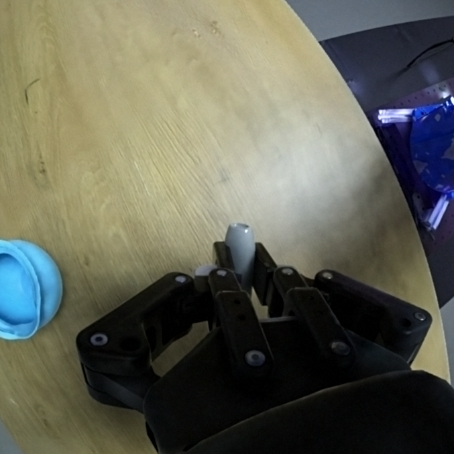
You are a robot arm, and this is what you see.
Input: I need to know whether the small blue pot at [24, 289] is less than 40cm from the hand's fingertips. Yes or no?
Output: yes
